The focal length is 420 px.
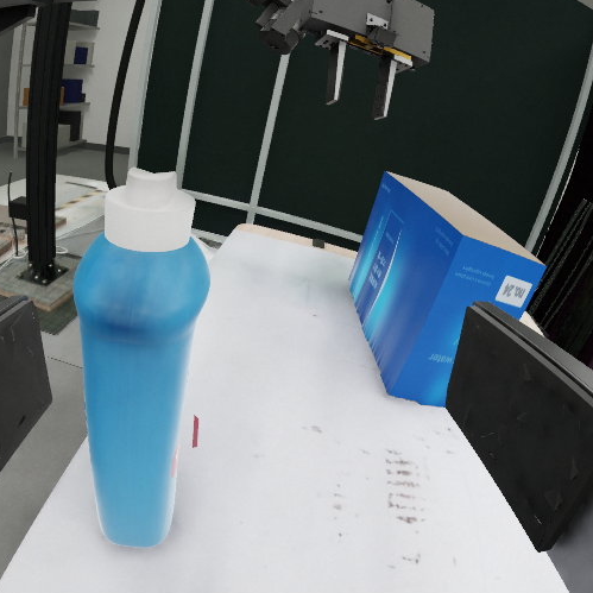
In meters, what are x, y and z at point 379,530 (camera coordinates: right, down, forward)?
(0.060, 0.155, 0.248)

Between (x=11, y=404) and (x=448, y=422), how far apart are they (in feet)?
1.253

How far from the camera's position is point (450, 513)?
0.273m

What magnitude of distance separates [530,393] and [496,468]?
0.016 meters

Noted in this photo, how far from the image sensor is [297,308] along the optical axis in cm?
48.9

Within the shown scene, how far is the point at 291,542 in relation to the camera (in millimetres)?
226

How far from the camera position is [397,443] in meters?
0.329

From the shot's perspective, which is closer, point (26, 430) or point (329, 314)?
point (26, 430)

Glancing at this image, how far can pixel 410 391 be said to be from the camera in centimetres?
37.5

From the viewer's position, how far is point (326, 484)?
27.4 cm

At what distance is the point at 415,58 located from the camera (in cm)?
44.8

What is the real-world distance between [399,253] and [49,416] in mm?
634

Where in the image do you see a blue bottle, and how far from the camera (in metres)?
(145, 358), 0.134 metres

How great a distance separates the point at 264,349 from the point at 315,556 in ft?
0.698

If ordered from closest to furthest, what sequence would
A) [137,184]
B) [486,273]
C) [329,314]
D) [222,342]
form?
[137,184], [486,273], [222,342], [329,314]

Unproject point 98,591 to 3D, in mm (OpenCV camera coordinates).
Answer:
(-102, 153, 162)

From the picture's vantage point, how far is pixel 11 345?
2.47 inches

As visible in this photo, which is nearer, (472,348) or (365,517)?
(472,348)
